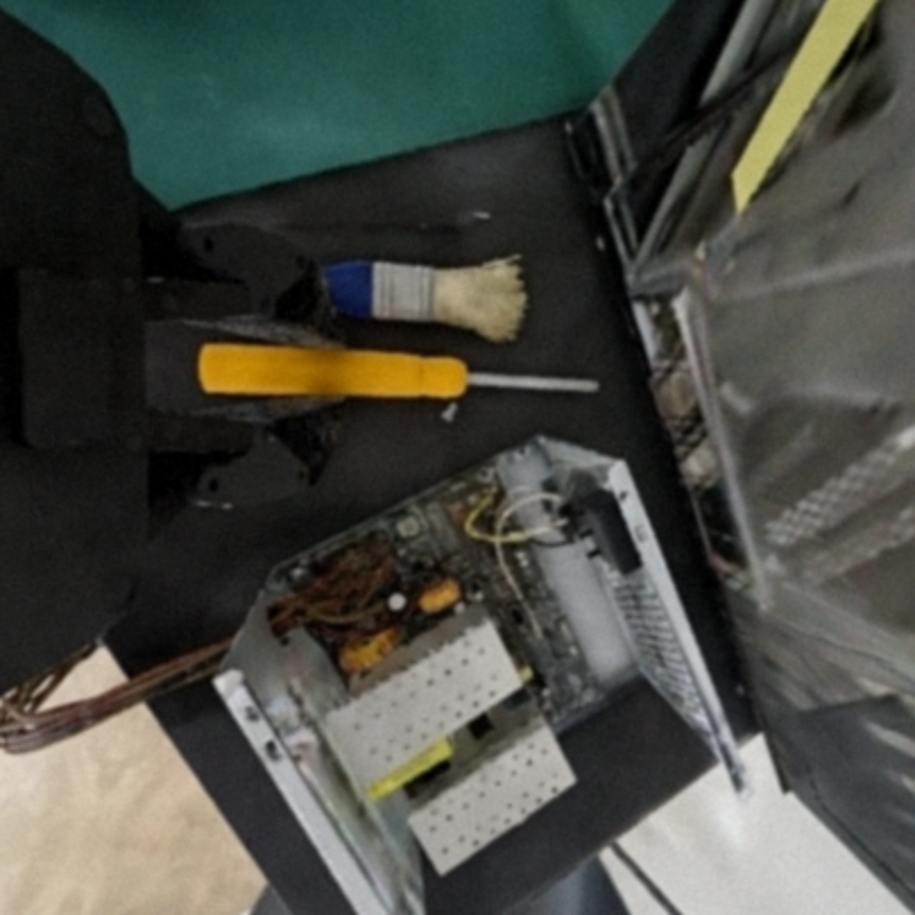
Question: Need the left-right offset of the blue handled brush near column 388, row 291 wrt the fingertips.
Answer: 0.8 inches right.

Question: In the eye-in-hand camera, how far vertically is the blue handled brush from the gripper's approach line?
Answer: 1.4 inches up.

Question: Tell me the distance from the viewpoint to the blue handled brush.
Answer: 8.1 inches.

